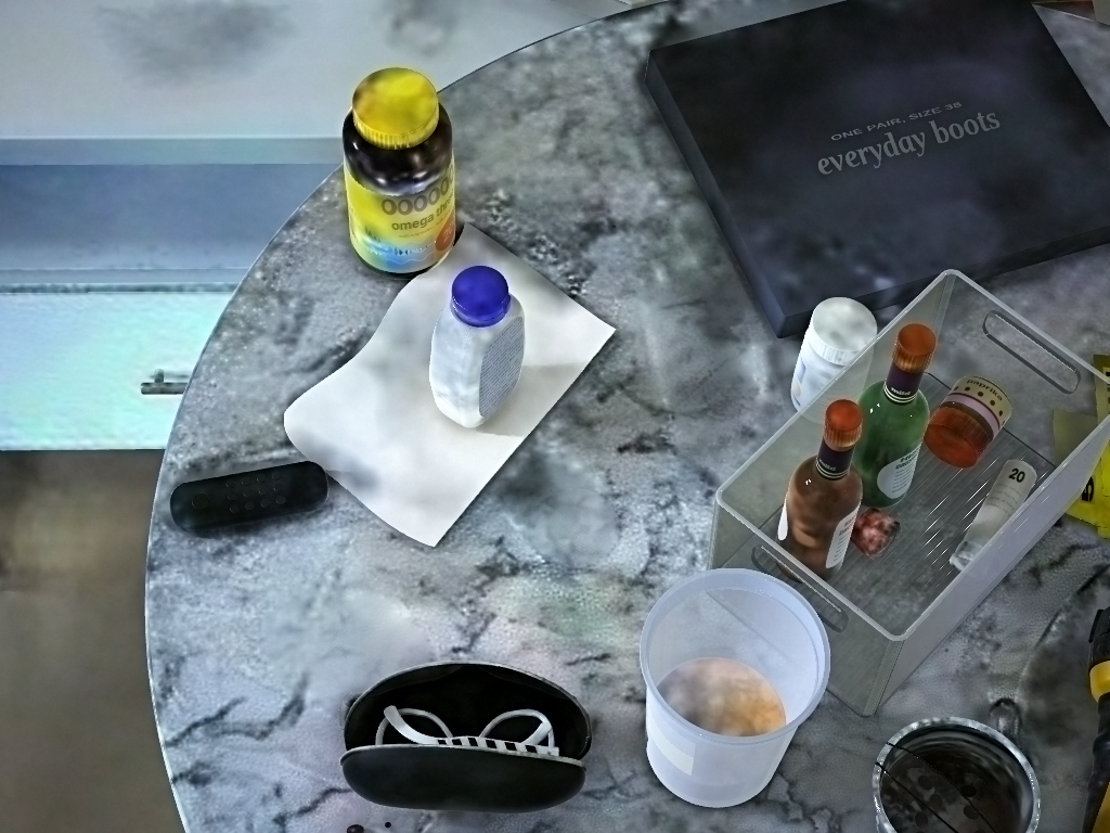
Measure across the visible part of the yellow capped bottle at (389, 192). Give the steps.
Physical span ≈ 7.6 cm
Opposite edges: (347, 195), (453, 188)
Span in the image = √((453 - 347)² + (195 - 188)²) = 106 px
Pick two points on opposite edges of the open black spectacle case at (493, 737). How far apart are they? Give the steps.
Physical span ≈ 16.0 cm
Opposite edges: (343, 737), (591, 737)
Span in the image = 591 - 343 = 248 px
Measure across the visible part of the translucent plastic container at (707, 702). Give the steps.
Physical span ≈ 10.7 cm
Opposite edges: (647, 688), (825, 688)
Span in the image = 825 - 647 = 178 px
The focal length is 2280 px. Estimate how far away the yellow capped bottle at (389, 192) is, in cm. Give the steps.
Depth = focal length · physical span / span in the image = 2280 · 7.6 / 106 = 163.5 cm
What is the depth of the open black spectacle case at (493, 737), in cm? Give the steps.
Depth = focal length · physical span / span in the image = 2280 · 16.0 / 248 = 147.1 cm
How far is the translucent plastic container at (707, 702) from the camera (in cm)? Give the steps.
Depth = focal length · physical span / span in the image = 2280 · 10.7 / 178 = 137.1 cm
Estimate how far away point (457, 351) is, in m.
1.532
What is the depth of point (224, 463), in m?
1.598
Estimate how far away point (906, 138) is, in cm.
172.9
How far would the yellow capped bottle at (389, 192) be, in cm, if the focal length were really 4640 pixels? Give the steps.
Depth = focal length · physical span / span in the image = 4640 · 7.6 / 106 = 332.7 cm
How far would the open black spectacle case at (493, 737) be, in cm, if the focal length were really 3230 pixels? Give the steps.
Depth = focal length · physical span / span in the image = 3230 · 16.0 / 248 = 208.4 cm
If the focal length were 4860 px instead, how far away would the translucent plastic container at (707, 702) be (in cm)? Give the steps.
Depth = focal length · physical span / span in the image = 4860 · 10.7 / 178 = 292.1 cm
